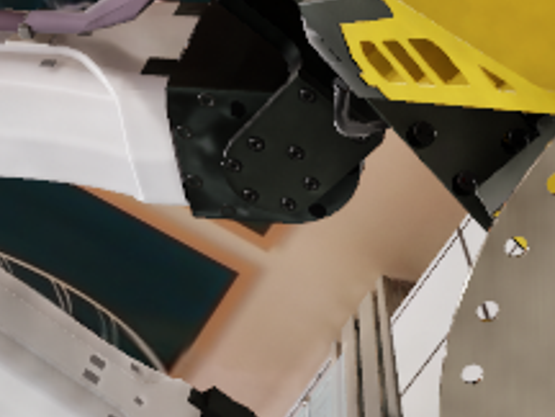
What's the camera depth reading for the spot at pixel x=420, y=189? Approximately 80.4 cm.
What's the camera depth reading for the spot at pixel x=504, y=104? Approximately 14.2 cm.
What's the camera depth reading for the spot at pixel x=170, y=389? Approximately 50.5 cm.
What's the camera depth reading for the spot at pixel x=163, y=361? Approximately 88.6 cm.
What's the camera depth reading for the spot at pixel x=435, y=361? Approximately 63.5 cm.
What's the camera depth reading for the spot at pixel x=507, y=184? Approximately 20.0 cm.
